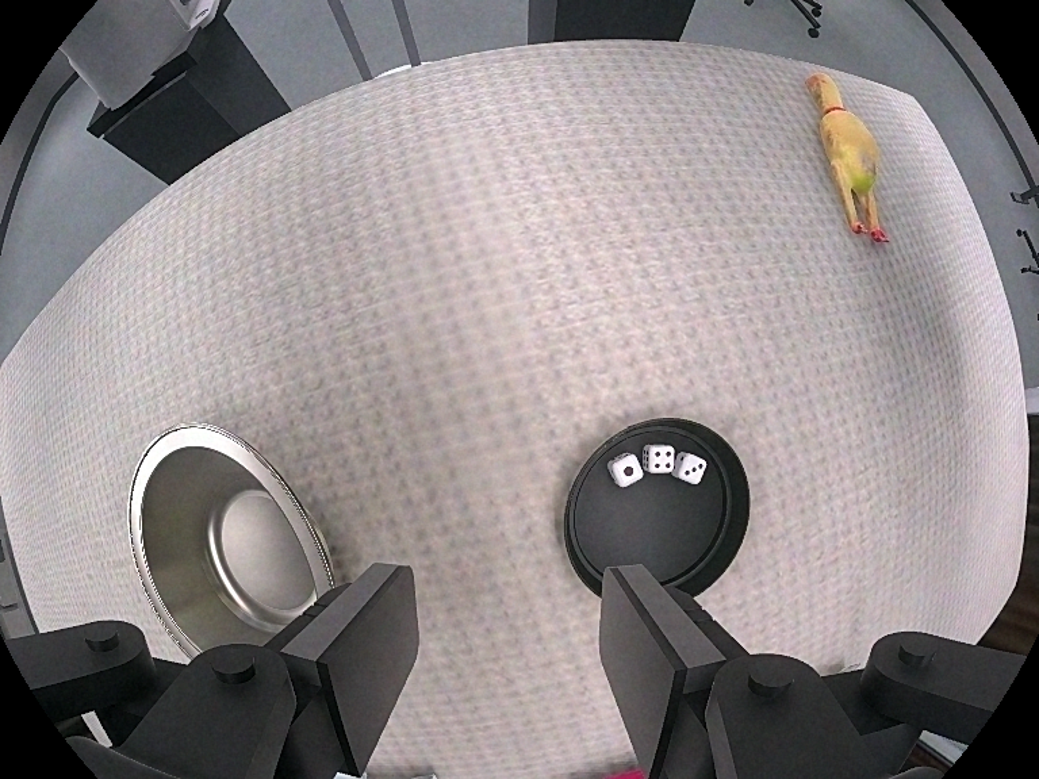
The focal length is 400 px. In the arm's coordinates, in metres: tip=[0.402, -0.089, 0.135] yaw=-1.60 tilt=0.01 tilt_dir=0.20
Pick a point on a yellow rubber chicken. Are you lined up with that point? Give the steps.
Yellow rubber chicken: pixel (852, 153)
Going straight down, the gripper lands at: (514, 507)
Offset right in the image ≈ 0.214 m
Offset up in the image ≈ 0.198 m
Image right, in the arm's axes = (cos(yaw), sin(yaw)) = (cos(-1.60), sin(-1.60)) = (-0.029, -1.000)
Image up, in the arm's axes = (-sin(yaw), cos(yaw)) = (1.000, -0.029)
Move = offset right × image right + offset up × image up = 0.214 × (-0.029, -1.000) + 0.198 × (1.000, -0.029) = (0.192, -0.220) m
Target = tip + move = (0.402, -0.089) + (0.192, -0.220) = (0.594, -0.309) m
Distance to move = √(0.192² + (-0.220)²) = 0.292 m
Lined up (within 0.02 m)? 0.292 ≥ 0.02, so no
